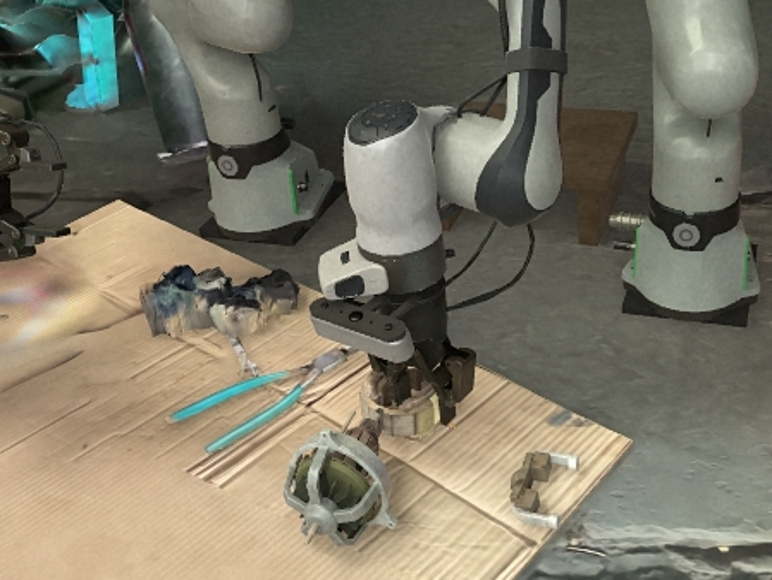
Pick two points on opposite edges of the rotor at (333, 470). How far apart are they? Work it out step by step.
True size ≈ 12.0 cm
Edges: (326, 428), (347, 545)
Apparent size = √((347 - 326)² + (545 - 428)²) = 119 px
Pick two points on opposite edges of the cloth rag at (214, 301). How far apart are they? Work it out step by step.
True size ≈ 20.5 cm
Edges: (140, 301), (297, 301)
Apparent size = 297 - 140 = 157 px
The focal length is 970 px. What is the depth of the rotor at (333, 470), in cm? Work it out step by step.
Distance = focal length · true size / apparent size = 970 · 12.0 / 119 = 97.8 cm
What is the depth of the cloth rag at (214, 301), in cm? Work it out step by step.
Distance = focal length · true size / apparent size = 970 · 20.5 / 157 = 126.7 cm
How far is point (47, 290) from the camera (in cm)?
144.0
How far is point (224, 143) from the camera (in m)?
1.451
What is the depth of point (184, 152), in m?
1.824
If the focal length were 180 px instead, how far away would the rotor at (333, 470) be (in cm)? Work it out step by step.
Distance = focal length · true size / apparent size = 180 · 12.0 / 119 = 18.2 cm
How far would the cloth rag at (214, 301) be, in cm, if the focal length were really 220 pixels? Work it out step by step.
Distance = focal length · true size / apparent size = 220 · 20.5 / 157 = 28.7 cm
